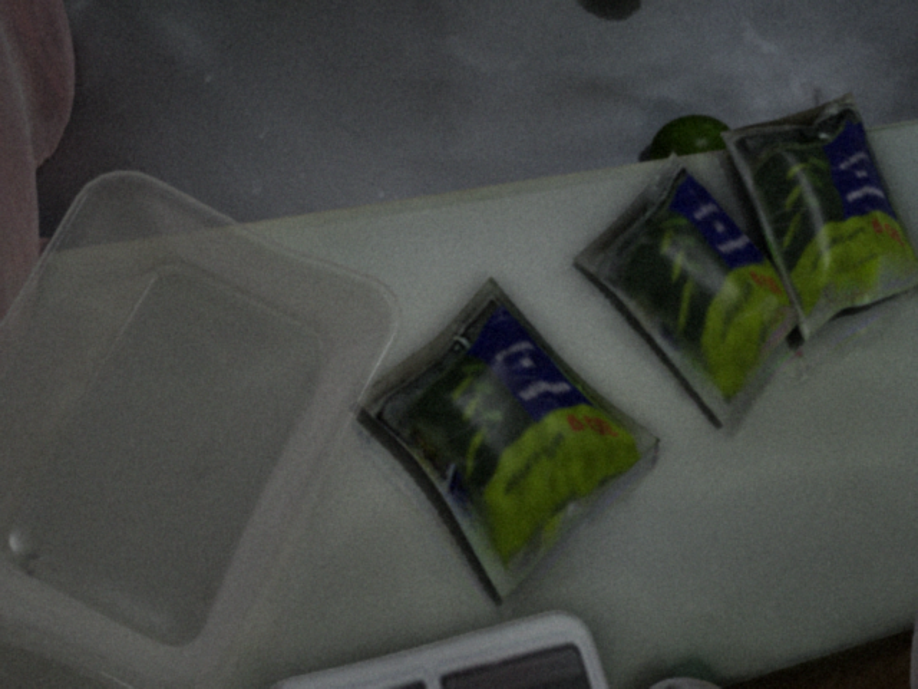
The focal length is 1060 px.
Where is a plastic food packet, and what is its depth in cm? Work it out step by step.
Position in the image: (838, 197)
Edges: (788, 116), (864, 305)
Apparent size = sqrt((864 - 788)**2 + (305 - 116)**2) = 204 px
Real size ~ 11.9 cm
Distance = focal length * real size / apparent size = 1060 * 11.9 / 204 = 61.8 cm
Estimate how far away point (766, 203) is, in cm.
59.4
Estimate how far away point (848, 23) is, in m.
0.785
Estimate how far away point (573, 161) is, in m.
0.707
